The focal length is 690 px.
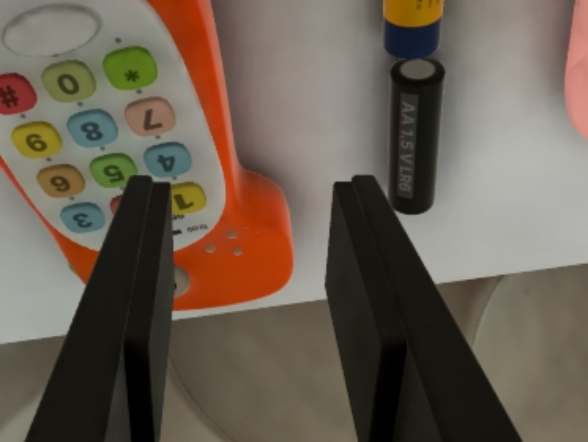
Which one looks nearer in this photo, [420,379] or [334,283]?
[420,379]

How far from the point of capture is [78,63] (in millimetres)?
152

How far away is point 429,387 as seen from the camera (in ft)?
0.25

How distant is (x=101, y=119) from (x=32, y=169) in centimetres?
2.8

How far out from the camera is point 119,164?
0.573 feet

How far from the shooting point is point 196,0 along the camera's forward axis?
0.15 metres

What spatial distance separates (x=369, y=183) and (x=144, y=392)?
52 mm

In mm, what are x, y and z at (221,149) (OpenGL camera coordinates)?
(-19, 19, -178)

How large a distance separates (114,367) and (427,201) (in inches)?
5.86

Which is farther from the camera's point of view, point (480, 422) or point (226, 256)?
point (226, 256)

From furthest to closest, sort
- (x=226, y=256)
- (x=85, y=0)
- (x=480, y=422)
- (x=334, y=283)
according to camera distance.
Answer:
1. (x=226, y=256)
2. (x=85, y=0)
3. (x=334, y=283)
4. (x=480, y=422)

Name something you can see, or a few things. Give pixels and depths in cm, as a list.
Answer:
- yellow battery (404, 30): 16.7 cm
- black battery (420, 119): 18.6 cm
- orange dinosaur toy phone (48, 33): 14.5 cm

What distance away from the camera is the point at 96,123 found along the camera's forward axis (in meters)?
0.16

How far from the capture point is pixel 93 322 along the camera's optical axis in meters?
0.08

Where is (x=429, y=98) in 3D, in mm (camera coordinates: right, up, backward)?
(35, 32, -182)

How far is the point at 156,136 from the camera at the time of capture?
0.17 metres

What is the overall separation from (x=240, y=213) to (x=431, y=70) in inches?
2.55

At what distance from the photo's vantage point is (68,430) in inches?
2.70
